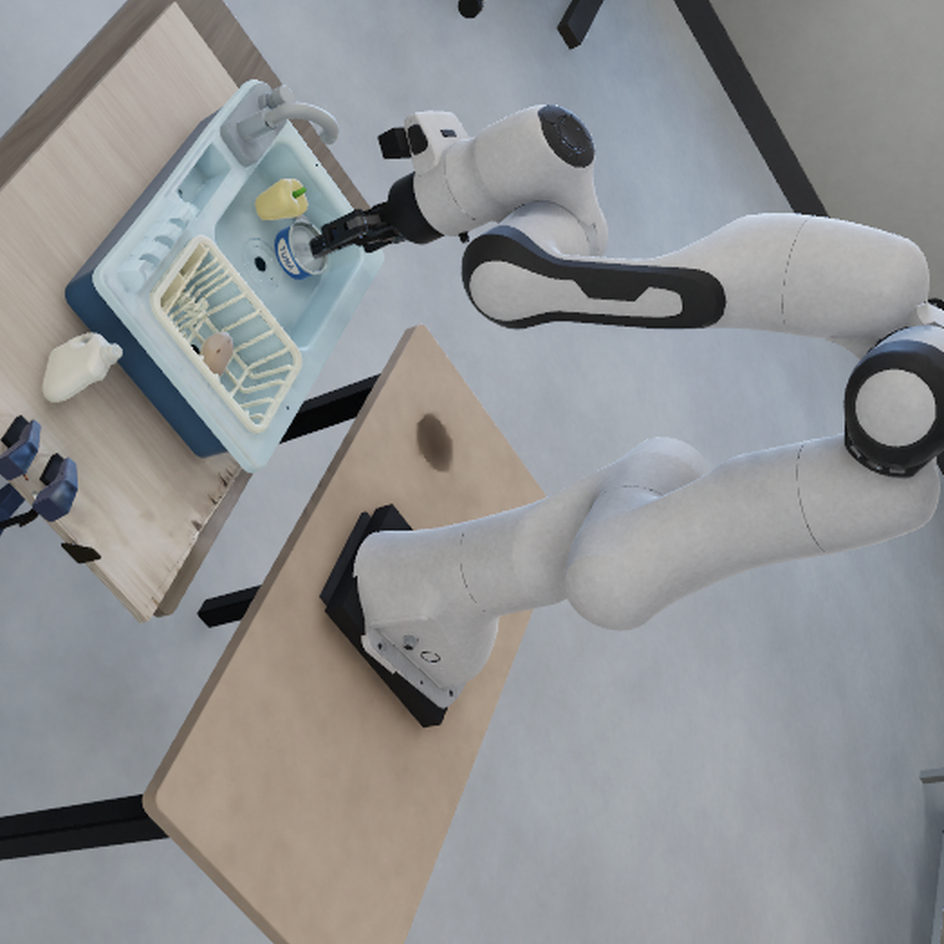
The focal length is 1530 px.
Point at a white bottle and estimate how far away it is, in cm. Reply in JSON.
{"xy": [74, 361], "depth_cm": 144.5}
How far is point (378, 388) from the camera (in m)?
1.92
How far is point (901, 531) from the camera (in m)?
1.40
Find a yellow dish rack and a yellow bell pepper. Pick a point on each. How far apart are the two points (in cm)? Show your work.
Yellow dish rack: at (172, 284), depth ≈ 153.8 cm
Yellow bell pepper: at (280, 199), depth ≈ 170.1 cm
Gap in the image plane ≈ 15.2 cm
Depth gap = 170.1 - 153.8 = 16.3 cm
Distance = √(gap in the image plane² + depth gap²) = √(15.2² + 16.3²) = 22.3 cm
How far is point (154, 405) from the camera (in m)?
1.57
